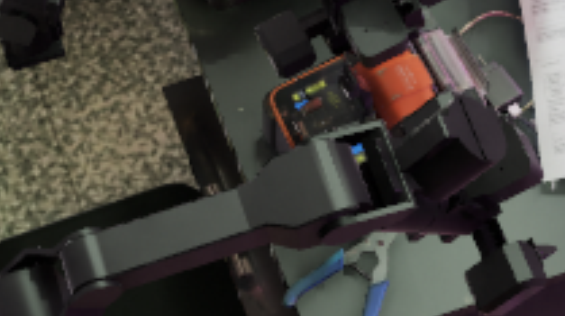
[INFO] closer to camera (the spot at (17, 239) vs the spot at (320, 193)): The spot at (320, 193)
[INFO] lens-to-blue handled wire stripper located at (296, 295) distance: 1.58 metres
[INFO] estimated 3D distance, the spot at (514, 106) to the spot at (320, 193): 0.59 metres
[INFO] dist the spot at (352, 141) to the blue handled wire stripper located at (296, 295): 0.43 metres
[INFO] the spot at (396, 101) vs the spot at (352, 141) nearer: The spot at (352, 141)
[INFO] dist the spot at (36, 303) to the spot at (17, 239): 0.81 metres
